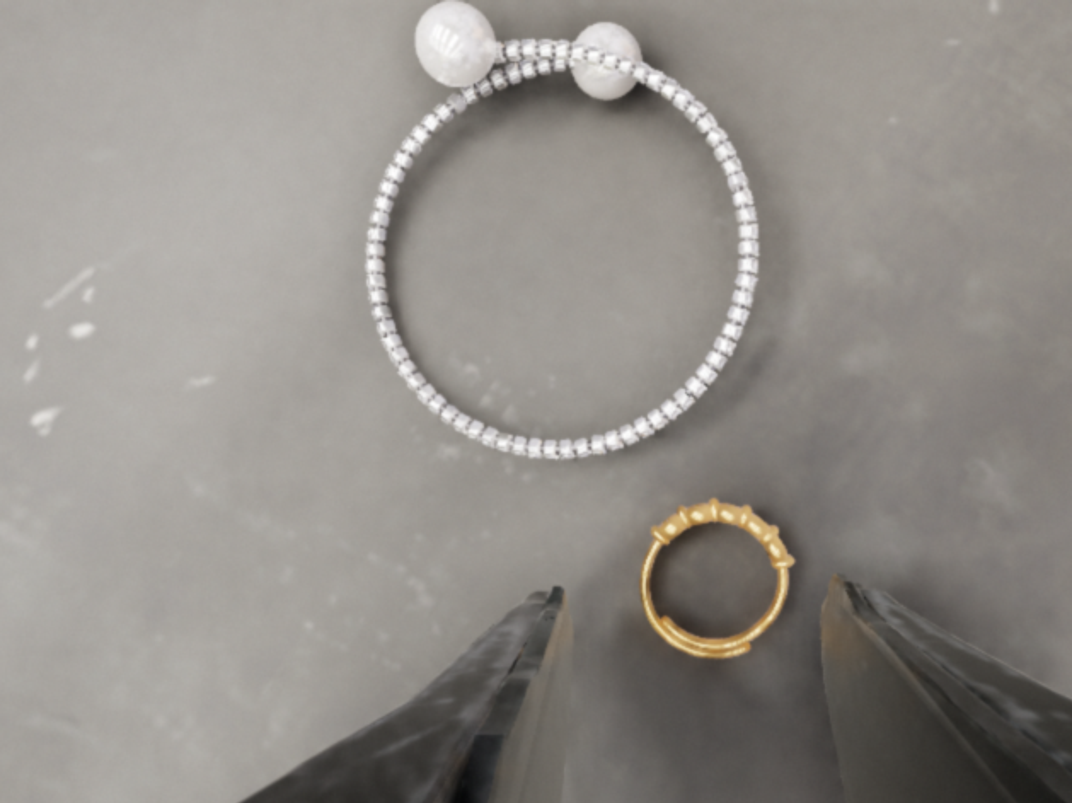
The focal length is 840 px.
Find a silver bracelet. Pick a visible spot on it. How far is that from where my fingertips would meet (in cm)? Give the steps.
Where the fingertips would meet: pixel (699, 559), depth ≈ 9.8 cm
Silver bracelet: pixel (469, 40), depth ≈ 11.0 cm
Ahead = object depth - fingertip depth = 11.0 - 9.8 = 1.2 cm
Right of the fingertips ≈ -2.9 cm
Down from the fingertips ≈ -6.6 cm
Distance = √(ahead² + right² + down²) = √(1.2² + (-2.9)² + (-6.6)²) = 7.3 cm
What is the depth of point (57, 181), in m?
0.126
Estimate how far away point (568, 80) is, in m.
0.127
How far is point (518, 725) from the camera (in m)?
0.063
